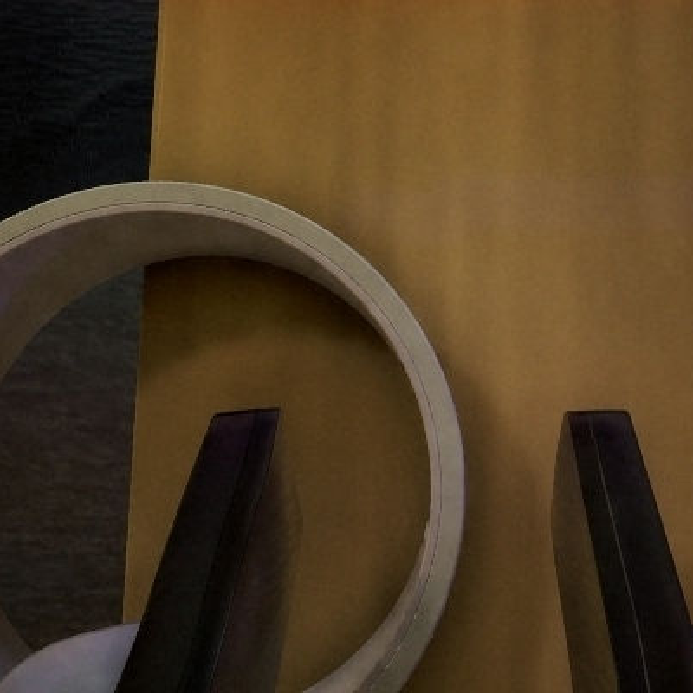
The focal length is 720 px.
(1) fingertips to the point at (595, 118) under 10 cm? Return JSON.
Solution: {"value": true}
